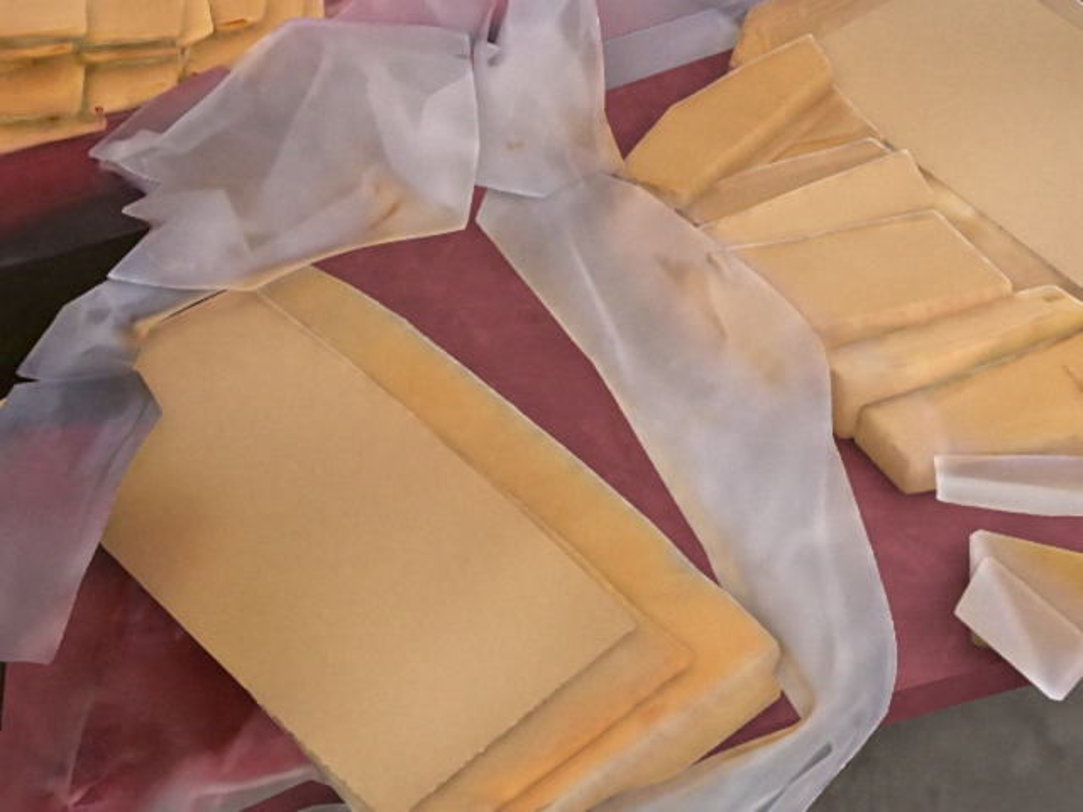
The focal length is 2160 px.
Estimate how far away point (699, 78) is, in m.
2.383
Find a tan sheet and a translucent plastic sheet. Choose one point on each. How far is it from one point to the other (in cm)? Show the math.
Tan sheet: pixel (246, 520), depth ~ 188.0 cm
Translucent plastic sheet: pixel (723, 383), depth ~ 190.7 cm
Offset in the image plane ~ 43.4 cm
Depth offset = 190.7 - 188.0 = 2.7 cm
Distance = sqrt(offset in the image plane**2 + depth offset**2) = sqrt(43.4**2 + 2.7**2) = 43.5 cm
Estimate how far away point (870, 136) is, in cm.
218.8
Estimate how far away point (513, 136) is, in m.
2.188
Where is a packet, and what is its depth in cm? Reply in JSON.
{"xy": [840, 264], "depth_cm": 199.0}
